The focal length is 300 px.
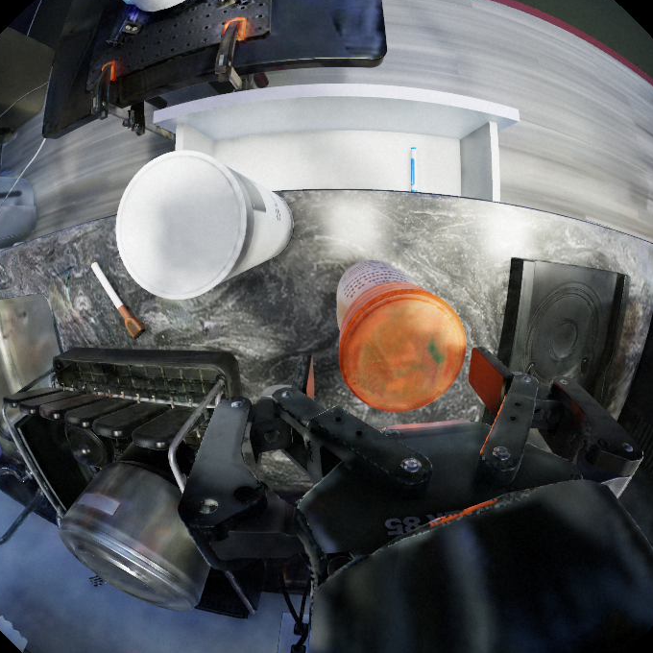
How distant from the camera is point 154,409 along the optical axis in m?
0.261

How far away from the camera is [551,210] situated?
3.314 ft

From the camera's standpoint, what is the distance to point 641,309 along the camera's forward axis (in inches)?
12.14

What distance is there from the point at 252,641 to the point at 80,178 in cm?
181.0

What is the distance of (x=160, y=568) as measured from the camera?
17.1 centimetres

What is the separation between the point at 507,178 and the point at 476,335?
106.2 centimetres

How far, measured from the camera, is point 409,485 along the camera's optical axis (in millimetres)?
62

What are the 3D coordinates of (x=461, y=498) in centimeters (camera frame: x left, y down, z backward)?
(-3.4, 4.3, -6.2)

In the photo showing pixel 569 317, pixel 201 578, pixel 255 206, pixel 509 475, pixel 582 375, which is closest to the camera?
pixel 509 475

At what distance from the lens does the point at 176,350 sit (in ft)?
1.149

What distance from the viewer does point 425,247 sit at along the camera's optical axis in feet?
0.998

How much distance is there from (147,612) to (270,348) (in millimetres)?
559

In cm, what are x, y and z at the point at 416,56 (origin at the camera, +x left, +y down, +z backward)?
(-36.3, -109.3, -84.5)

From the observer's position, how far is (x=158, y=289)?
0.475 feet

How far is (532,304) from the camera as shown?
0.305 metres

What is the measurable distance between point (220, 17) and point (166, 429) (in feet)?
1.688

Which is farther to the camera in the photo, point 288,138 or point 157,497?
point 288,138

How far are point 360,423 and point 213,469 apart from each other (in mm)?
44

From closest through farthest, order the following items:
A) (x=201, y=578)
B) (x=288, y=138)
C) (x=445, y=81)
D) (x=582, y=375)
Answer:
(x=201, y=578) → (x=582, y=375) → (x=288, y=138) → (x=445, y=81)

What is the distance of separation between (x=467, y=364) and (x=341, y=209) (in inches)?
9.21

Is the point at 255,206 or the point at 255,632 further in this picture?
the point at 255,632

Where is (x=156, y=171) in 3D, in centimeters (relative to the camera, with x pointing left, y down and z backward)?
(8.8, -8.1, -12.6)

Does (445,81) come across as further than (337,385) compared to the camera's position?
Yes
